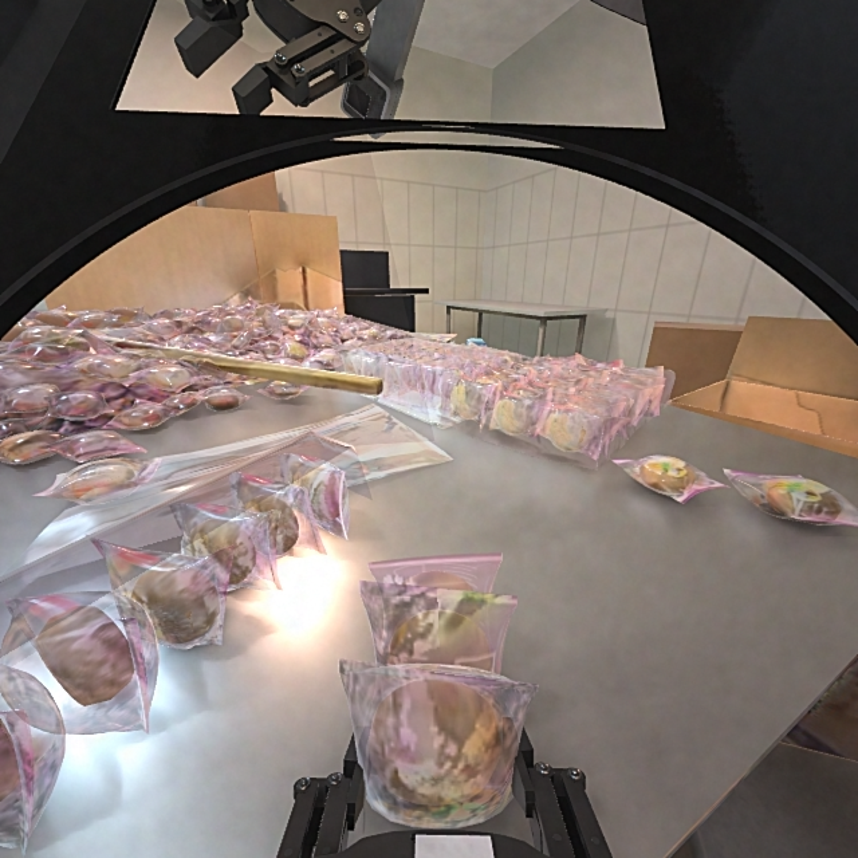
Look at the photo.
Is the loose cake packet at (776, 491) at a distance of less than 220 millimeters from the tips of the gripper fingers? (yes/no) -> No.
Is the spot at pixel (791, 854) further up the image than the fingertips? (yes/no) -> No.
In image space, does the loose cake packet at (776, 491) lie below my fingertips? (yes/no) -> No.
